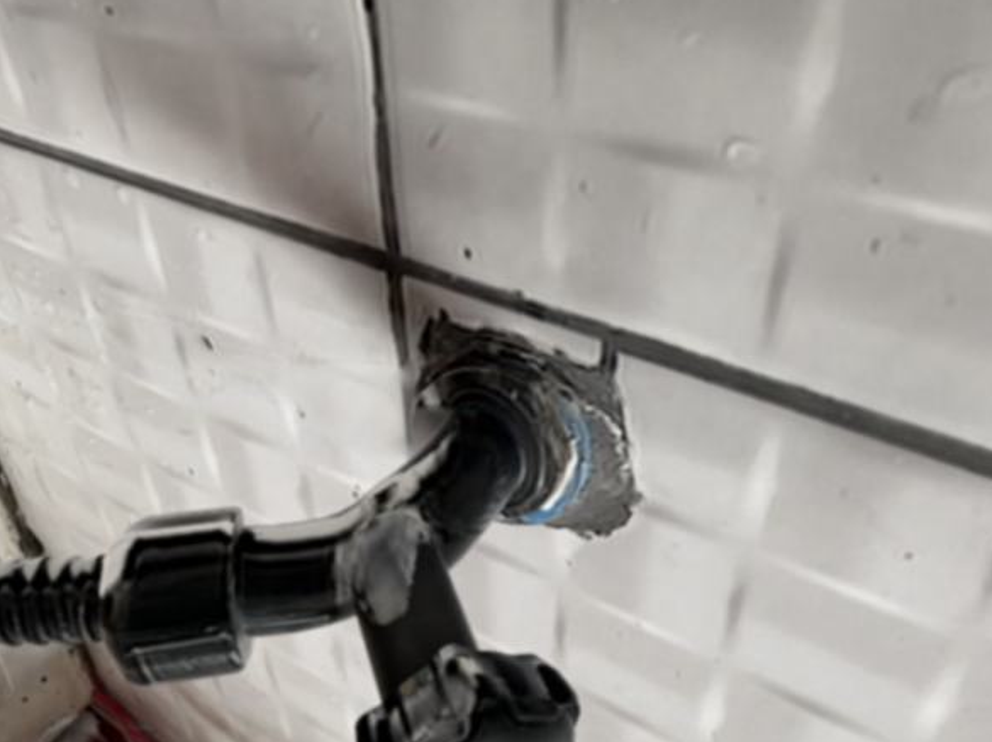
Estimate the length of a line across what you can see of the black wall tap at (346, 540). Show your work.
Real span ≈ 9.4 cm
Edge pixels: (115, 668), (615, 392)
Span in pixels = √((615 - 115)² + (668 - 392)²) = 571 px
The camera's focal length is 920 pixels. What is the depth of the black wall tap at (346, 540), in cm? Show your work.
Distance = focal length · real span / span in pixels = 920 · 9.4 / 571 = 15.1 cm
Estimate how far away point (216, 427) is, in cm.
26.0
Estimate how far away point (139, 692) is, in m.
0.444
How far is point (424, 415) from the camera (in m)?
0.181
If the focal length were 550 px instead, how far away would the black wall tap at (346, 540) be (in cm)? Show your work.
Distance = focal length · real span / span in pixels = 550 · 9.4 / 571 = 9.1 cm
